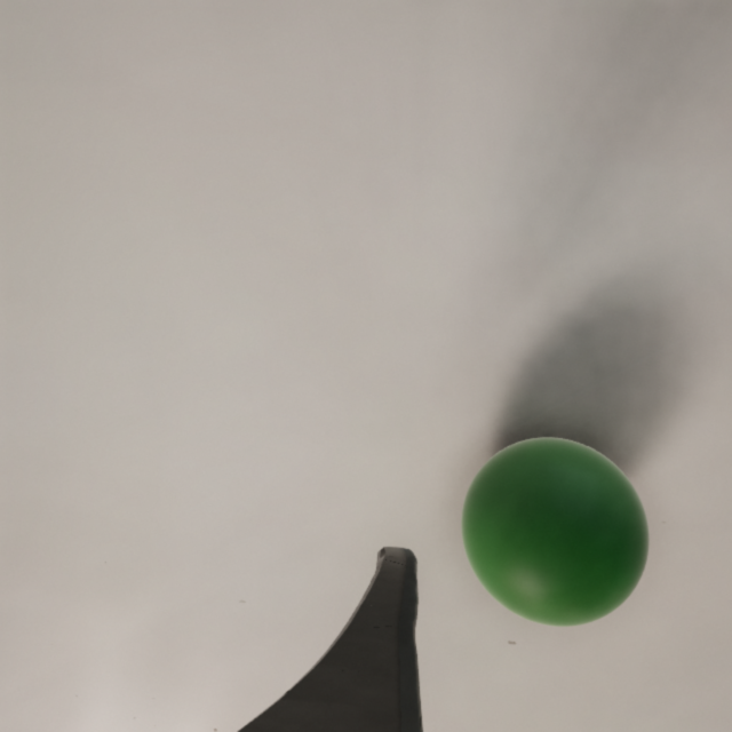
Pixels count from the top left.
hmm, the spot at pixel (80, 284)... left of my hand or right?

Relative to the end effector, the spot at pixel (80, 284) falls on the left.

Please say if the green ball at (520, 533) is on the left or right of the tool.

The side of the gripper that the green ball at (520, 533) is on is the left.

Whether the spot at pixel (689, 125) is to the gripper's right. Write 1 for yes and 0 for no.

1

Compute the depth of the green ball at (520, 533) in camera coordinates. Give it in centimetres.

The estimated depth of the green ball at (520, 533) from the camera is 12.6 centimetres.

Report the horizontal and vertical correction that brings the gripper in line with the spot at pixel (710, 650). Give it in centimetres.

To point right at the spot at pixel (710, 650), I need to shift 5.6 centimetres to the right and 5.1 centimetres down.

Would moving the gripper 10 centimetres in its pointing direction leave it still before the spot at pixel (710, 650)? Write 1 for yes and 0 for no.

0

